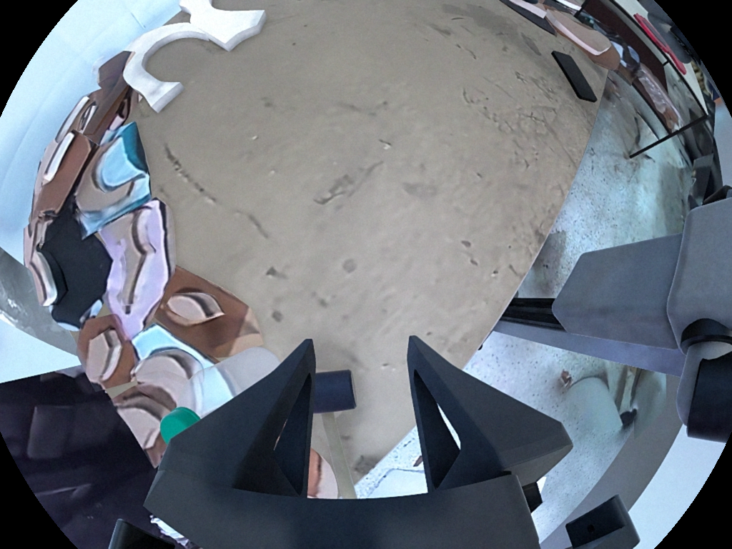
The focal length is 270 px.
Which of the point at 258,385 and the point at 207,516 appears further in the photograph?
the point at 258,385

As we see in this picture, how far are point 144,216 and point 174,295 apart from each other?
16.6 centimetres

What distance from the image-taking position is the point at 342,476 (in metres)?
0.338

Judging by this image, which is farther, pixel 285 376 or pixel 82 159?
pixel 82 159

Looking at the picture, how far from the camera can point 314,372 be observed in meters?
0.112

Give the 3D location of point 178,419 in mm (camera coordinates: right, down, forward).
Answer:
(-138, 106, 149)

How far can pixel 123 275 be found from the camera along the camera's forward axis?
14.49 inches

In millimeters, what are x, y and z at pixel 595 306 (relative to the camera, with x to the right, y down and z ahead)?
(371, 51, 332)

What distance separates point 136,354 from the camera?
0.355 meters

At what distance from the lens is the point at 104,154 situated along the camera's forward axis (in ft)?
1.228

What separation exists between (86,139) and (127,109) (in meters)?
0.123

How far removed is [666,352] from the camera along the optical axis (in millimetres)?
239

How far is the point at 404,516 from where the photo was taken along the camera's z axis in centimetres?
3.1

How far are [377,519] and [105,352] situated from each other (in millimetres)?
575

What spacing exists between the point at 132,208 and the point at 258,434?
0.557 metres

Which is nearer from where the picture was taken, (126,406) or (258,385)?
(258,385)

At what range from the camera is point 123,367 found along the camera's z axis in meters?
0.344
